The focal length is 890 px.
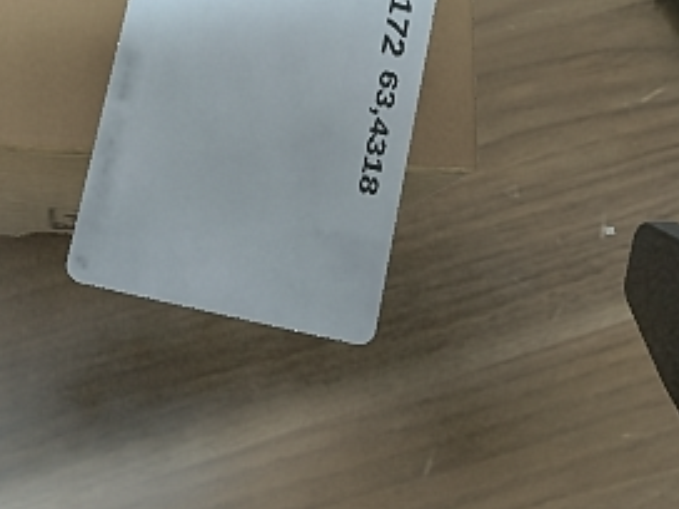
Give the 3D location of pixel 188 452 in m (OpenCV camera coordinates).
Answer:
(-0.040, 0.052, 0.231)

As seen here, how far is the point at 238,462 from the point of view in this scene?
235 mm

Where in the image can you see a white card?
[330, 38]

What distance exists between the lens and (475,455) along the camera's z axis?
257 mm

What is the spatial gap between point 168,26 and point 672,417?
0.20 meters

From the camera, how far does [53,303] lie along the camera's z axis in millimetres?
225

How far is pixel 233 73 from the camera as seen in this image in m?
0.15

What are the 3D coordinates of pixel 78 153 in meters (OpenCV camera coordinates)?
(-0.044, -0.017, 0.146)

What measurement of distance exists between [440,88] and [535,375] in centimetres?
12.4

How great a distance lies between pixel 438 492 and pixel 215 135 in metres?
0.14

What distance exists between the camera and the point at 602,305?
275 millimetres

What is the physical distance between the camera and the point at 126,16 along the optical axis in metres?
0.15

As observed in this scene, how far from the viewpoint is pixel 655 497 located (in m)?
0.27

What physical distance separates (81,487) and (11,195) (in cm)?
8.6

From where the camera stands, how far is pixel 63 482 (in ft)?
0.72
